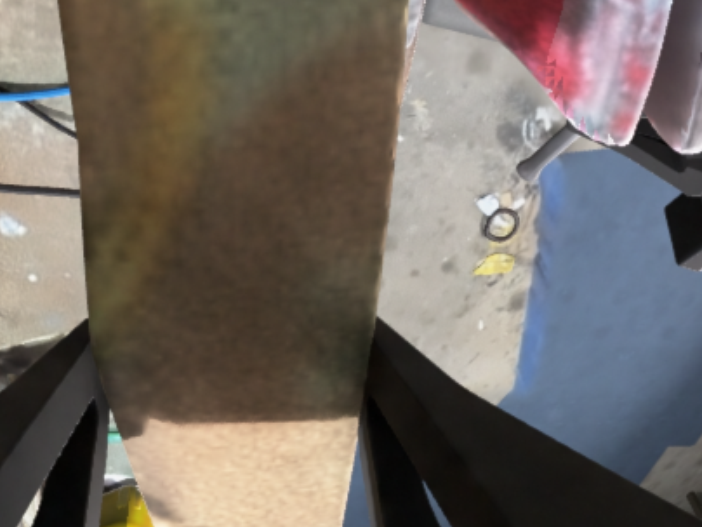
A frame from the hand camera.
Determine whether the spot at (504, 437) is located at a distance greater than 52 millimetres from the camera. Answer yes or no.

yes

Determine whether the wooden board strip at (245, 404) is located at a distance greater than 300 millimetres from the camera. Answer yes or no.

no

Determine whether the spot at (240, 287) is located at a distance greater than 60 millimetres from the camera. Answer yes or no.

yes

